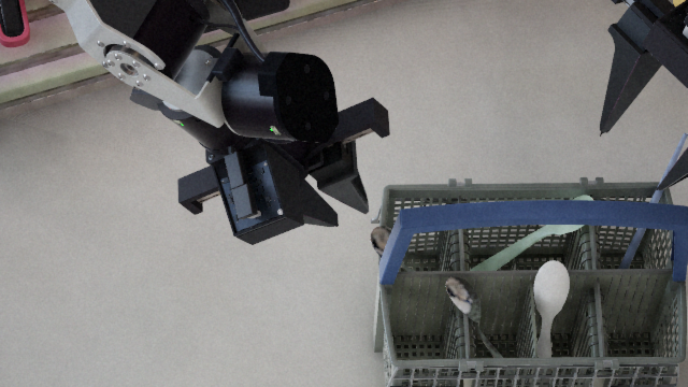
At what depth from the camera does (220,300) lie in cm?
212.1

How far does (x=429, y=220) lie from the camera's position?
1924 mm

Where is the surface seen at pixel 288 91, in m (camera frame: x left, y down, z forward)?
(0.036, -0.066, 1.765)

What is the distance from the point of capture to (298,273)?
2135mm

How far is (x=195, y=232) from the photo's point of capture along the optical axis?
2.148 meters

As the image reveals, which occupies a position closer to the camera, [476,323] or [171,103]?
[171,103]

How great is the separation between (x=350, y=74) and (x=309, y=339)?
0.241m

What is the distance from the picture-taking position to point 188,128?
183.0 cm

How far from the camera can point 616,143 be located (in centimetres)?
220.4

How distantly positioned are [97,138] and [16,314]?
0.550 feet

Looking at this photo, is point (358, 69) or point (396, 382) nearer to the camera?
point (396, 382)

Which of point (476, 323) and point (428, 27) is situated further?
point (428, 27)

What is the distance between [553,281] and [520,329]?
0.279ft

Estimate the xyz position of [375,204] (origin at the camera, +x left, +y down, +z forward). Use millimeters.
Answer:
(-25, 9, 2167)

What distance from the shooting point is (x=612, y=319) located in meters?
2.087

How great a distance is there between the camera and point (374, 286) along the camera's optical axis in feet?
6.997

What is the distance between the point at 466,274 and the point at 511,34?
0.310 m

